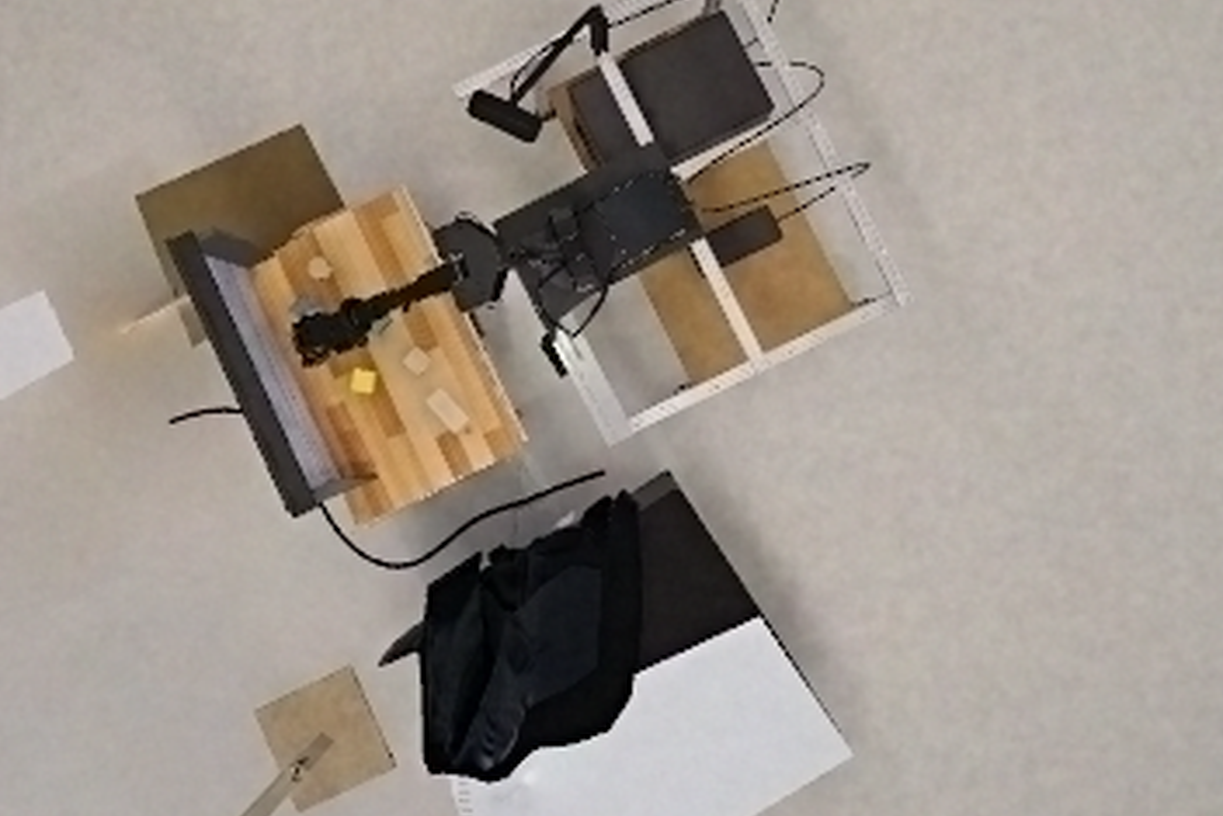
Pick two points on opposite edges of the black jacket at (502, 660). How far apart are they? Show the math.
Actual size ≈ 32.7 cm
Endpoints: (421, 697), (642, 597)
Size in the image = sqrt((642 - 421)^2 + (697 - 597)^2) = 243 px
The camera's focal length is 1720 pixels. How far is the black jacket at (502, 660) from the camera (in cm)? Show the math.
Distance = focal length * actual size / size in the image = 1720 * 32.7 / 243 = 231.5 cm
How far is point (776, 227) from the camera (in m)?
2.661
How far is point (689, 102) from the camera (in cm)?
243.8
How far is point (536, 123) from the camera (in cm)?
199.6
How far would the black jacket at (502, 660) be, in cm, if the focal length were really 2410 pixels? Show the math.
Distance = focal length * actual size / size in the image = 2410 * 32.7 / 243 = 324.3 cm
